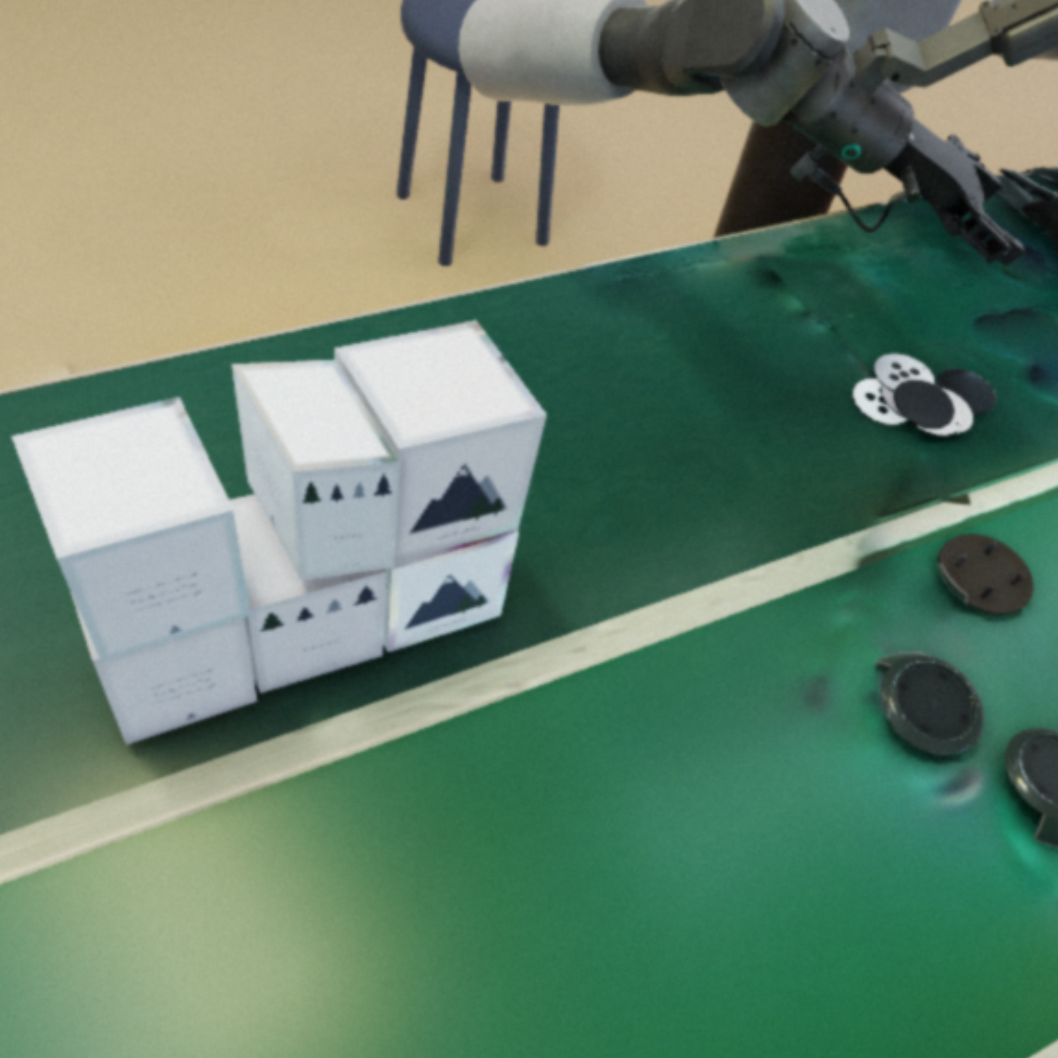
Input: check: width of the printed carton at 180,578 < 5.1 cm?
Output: no
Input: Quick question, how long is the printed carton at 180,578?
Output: About 14.2 cm, I think.
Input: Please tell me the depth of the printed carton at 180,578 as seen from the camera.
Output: About 59.3 cm.
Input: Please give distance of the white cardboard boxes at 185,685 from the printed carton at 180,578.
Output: Somewhere around 12.1 cm.
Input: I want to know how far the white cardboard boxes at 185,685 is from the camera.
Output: The depth is 69.0 cm.
